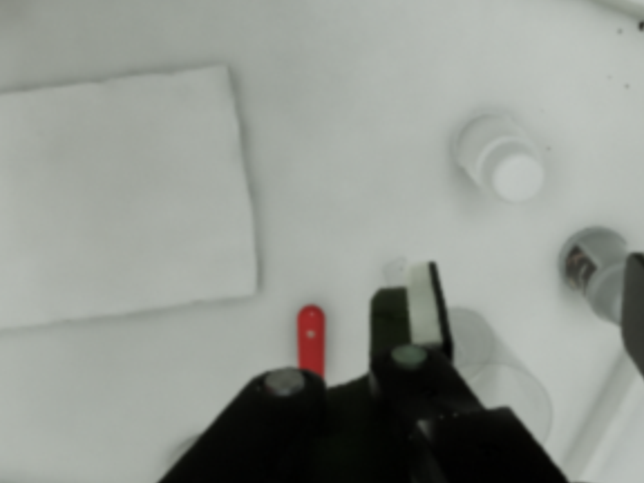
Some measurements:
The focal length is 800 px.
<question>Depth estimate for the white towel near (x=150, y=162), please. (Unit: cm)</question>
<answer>46.0 centimetres.</answer>
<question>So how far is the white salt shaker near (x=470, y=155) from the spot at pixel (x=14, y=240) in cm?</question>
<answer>26.8 centimetres.</answer>
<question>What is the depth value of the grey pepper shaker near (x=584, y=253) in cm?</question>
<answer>47.4 centimetres.</answer>
